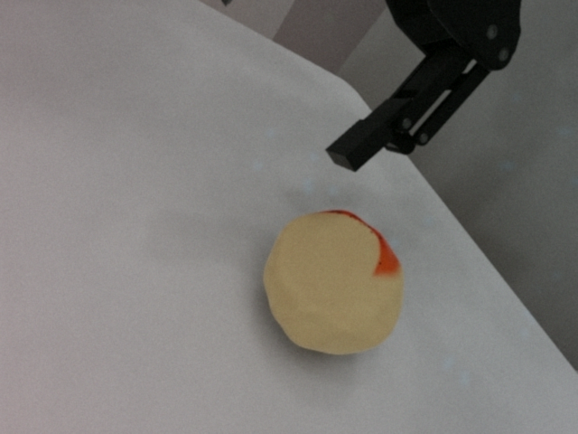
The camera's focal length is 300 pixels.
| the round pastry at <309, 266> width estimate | 5 centimeters |
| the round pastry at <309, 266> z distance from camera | 11 centimeters |
